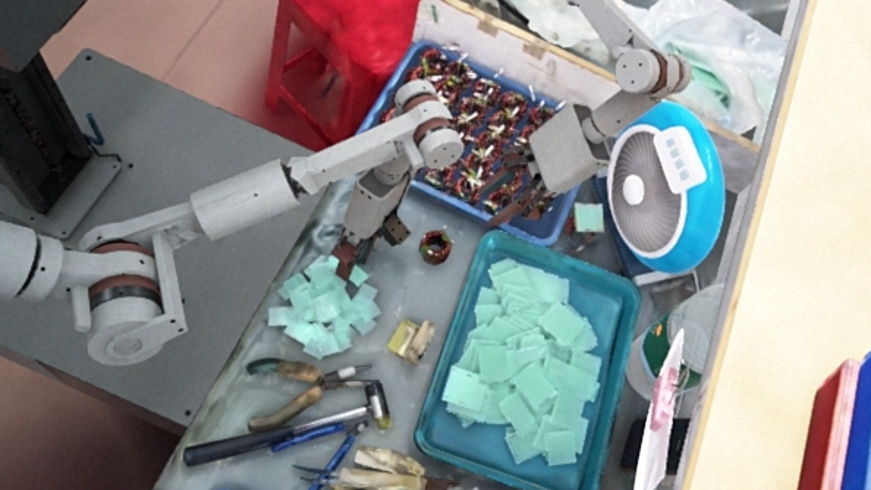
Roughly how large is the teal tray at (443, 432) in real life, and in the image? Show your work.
True size ~ 33.4 cm
Opposite edges: (498, 481), (577, 259)
Size in the image = sqrt((577 - 498)**2 + (481 - 259)**2) = 236 px
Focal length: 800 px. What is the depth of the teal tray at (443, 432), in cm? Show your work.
Distance = focal length * true size / size in the image = 800 * 33.4 / 236 = 113.2 cm
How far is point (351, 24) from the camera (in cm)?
161.7
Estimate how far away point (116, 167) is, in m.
1.462
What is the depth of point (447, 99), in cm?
123.7
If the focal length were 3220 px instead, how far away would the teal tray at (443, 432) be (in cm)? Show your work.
Distance = focal length * true size / size in the image = 3220 * 33.4 / 236 = 455.7 cm
